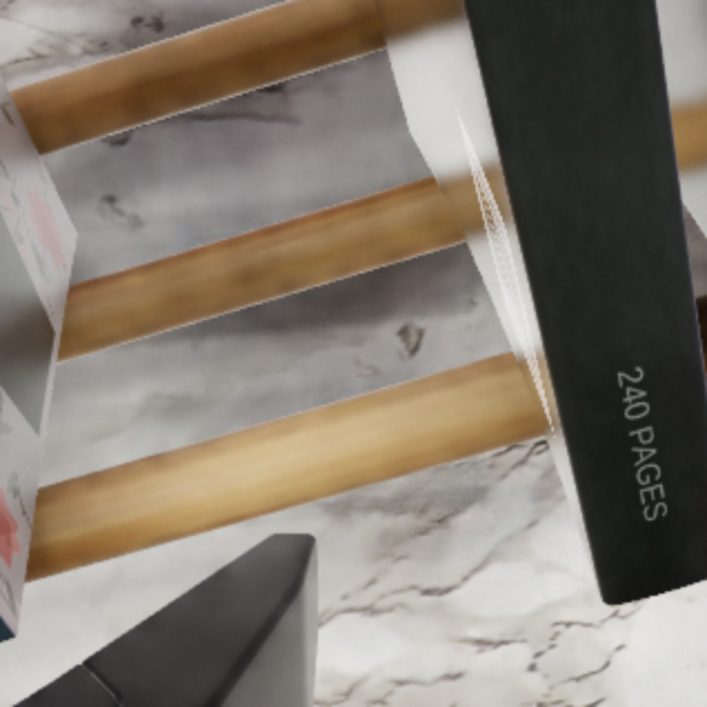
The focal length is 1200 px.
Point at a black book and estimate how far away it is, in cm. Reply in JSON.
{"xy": [570, 185], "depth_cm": 11.0}
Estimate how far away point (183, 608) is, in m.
0.09
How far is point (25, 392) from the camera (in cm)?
20.6
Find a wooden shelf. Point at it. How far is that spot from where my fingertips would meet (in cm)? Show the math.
Where the fingertips would meet: at (516, 590), depth ~ 11.2 cm
Wooden shelf: at (201, 503), depth ~ 19.4 cm
Forward = object depth - fingertip depth = 19.4 - 11.2 = 8.2 cm
Right of the fingertips ~ -4.2 cm
Down from the fingertips ~ -0.7 cm
Straight-line distance = sqrt(forward**2 + right**2 + down**2) = sqrt(8.2**2 + (-4.2)**2 + (-0.7)**2) = 9.2 cm
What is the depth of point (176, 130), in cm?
29.7
